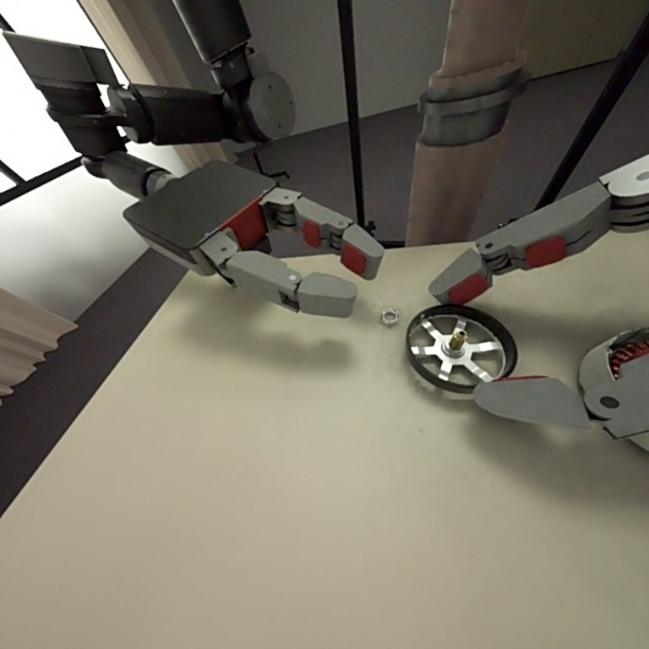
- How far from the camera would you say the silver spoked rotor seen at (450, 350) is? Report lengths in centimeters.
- It's roughly 18.8 centimeters from the lens.
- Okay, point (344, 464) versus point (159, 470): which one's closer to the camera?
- Point (344, 464) is closer to the camera.
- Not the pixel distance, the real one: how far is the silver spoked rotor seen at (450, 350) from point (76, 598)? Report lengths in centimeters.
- ~36.1 centimeters
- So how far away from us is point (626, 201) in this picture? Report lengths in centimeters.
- Looks like 12.9 centimeters.
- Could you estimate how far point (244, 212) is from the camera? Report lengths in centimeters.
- Close to 22.5 centimeters.
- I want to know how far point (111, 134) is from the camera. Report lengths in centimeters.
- Depth: 27.5 centimeters.
